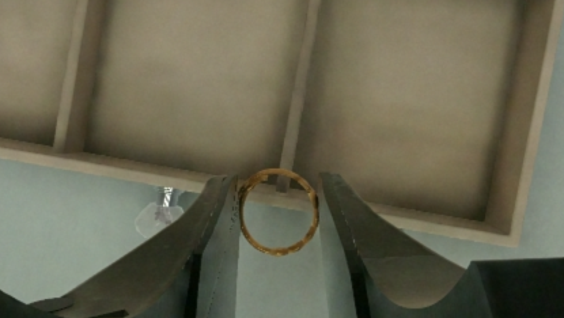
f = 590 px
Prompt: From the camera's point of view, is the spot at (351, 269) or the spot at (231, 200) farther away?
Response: That would be the spot at (231, 200).

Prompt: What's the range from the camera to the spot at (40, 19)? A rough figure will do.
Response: Roughly 8 inches from the viewpoint.

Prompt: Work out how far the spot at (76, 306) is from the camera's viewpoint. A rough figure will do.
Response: 3 inches from the camera.

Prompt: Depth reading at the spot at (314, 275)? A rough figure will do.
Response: 8 inches or so.

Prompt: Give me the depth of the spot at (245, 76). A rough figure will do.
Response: 8 inches.

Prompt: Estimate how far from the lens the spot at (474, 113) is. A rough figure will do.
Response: I'd estimate 8 inches.

